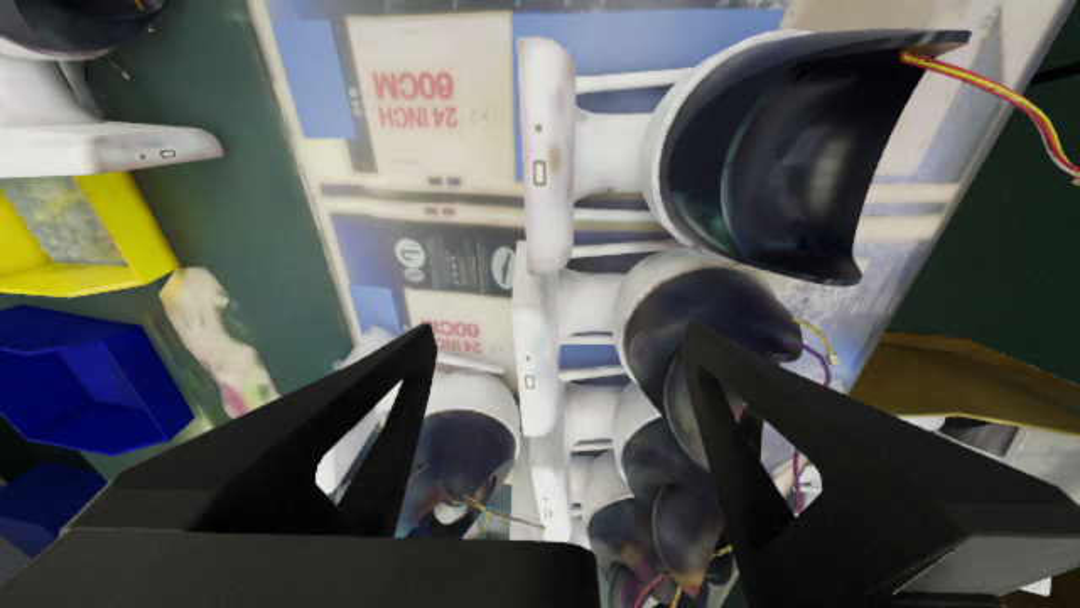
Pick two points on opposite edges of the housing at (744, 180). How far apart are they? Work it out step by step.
Actual size ~ 11.0 cm
Edges: (744, 40), (744, 263)
Size in pixels = 263 - 40 = 223 px
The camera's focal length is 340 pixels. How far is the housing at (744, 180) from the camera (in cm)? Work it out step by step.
Distance = focal length * actual size / size in pixels = 340 * 11.0 / 223 = 16.8 cm
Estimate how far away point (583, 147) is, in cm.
21.9
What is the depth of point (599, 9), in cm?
22.9
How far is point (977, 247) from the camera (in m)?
0.903
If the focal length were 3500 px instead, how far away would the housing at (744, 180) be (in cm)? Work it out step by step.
Distance = focal length * actual size / size in pixels = 3500 * 11.0 / 223 = 172.6 cm
